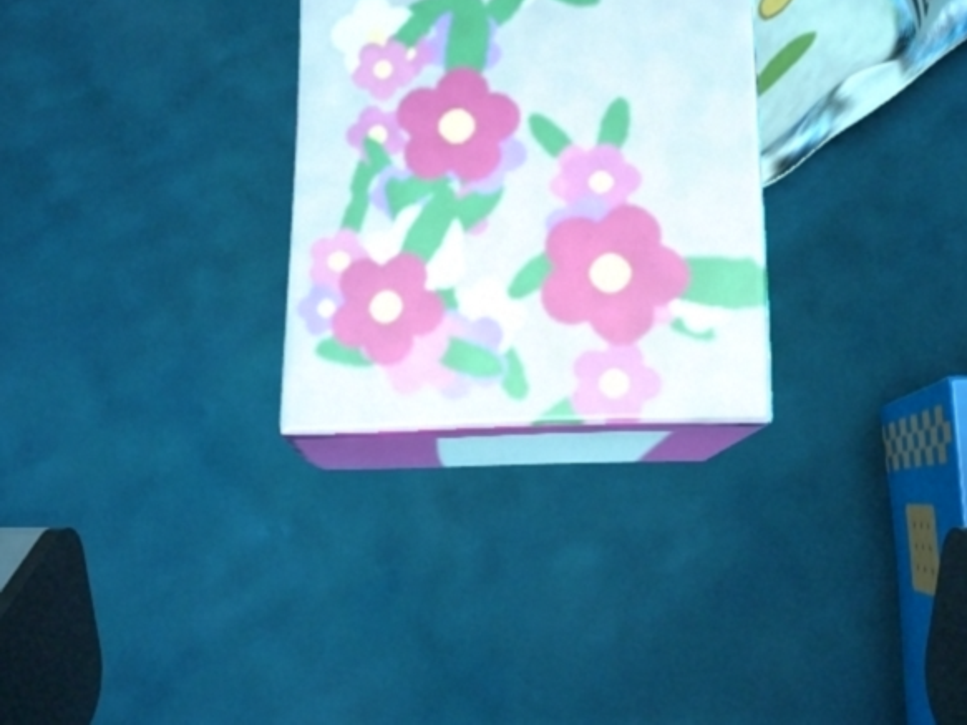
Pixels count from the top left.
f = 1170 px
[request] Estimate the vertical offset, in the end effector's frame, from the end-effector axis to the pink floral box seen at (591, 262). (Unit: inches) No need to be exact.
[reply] Shift 1 in up.
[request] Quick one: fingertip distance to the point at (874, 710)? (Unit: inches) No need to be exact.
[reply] About 7 in straight-line.
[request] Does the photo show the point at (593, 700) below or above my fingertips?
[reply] The point at (593, 700) appears below the fingertips in the photo.
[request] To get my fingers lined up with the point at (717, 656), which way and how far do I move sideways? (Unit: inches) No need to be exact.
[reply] About 2 in to the right, I think.
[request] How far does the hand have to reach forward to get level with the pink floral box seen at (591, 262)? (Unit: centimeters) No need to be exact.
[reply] Estimated 3 cm.
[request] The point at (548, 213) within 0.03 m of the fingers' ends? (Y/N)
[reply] N
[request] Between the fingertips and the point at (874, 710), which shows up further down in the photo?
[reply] The point at (874, 710) is further down in the photo.
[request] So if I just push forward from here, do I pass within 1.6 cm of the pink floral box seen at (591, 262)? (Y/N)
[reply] N
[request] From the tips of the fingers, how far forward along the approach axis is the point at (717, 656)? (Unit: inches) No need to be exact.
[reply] 5 in forward.
